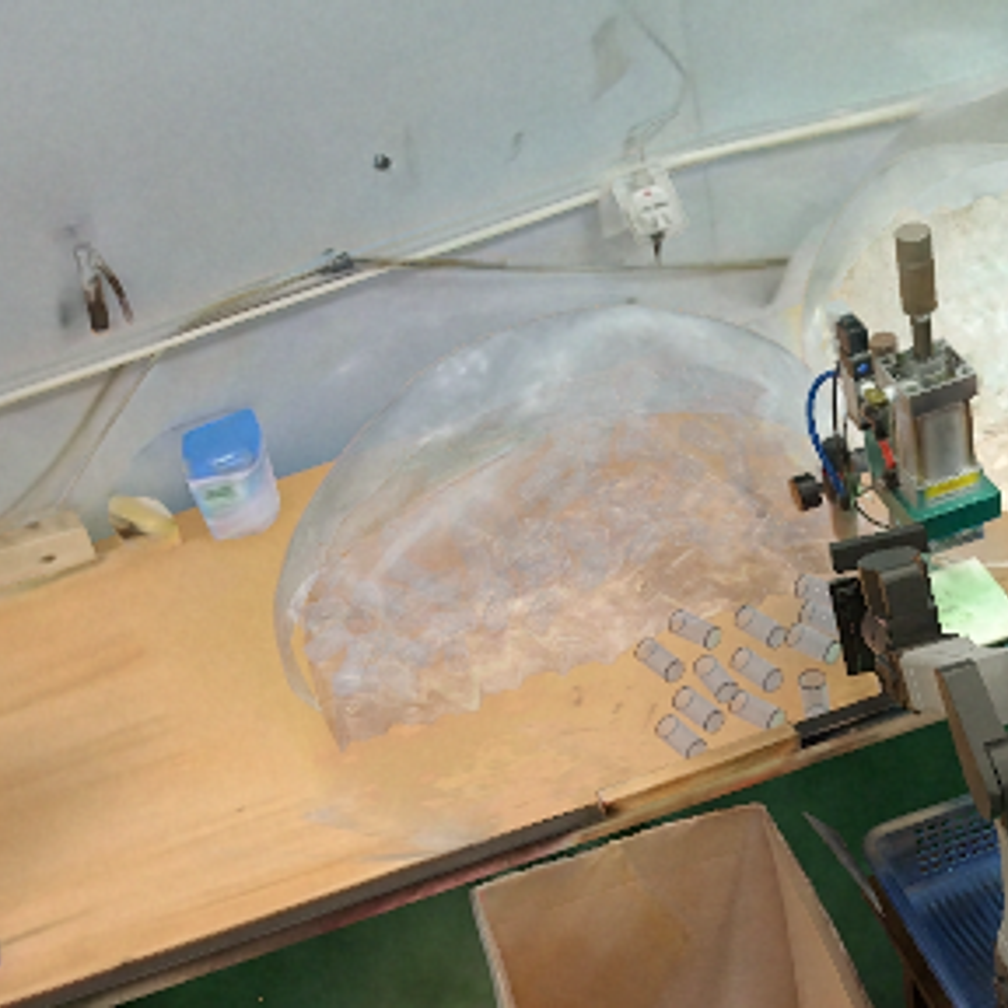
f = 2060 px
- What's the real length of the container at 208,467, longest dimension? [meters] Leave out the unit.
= 0.16
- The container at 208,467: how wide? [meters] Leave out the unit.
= 0.11
